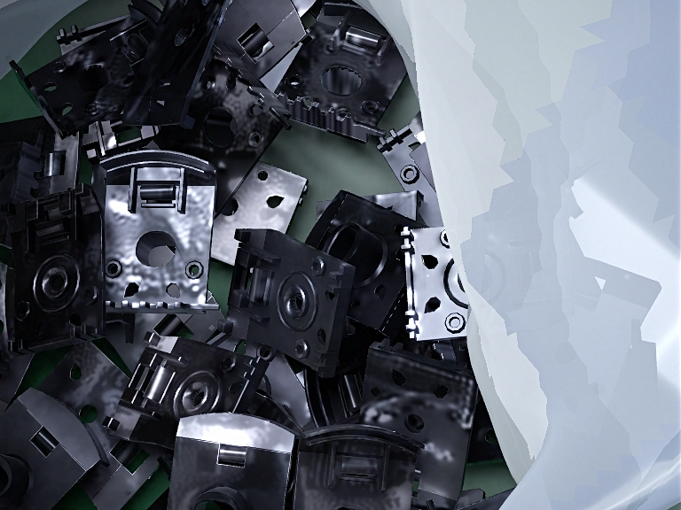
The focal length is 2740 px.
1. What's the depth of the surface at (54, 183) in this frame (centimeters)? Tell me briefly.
Somewhere near 94 centimeters.
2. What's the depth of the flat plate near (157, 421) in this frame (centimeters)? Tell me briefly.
Somewhere near 90 centimeters.
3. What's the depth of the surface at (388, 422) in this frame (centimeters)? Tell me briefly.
Somewhere near 86 centimeters.
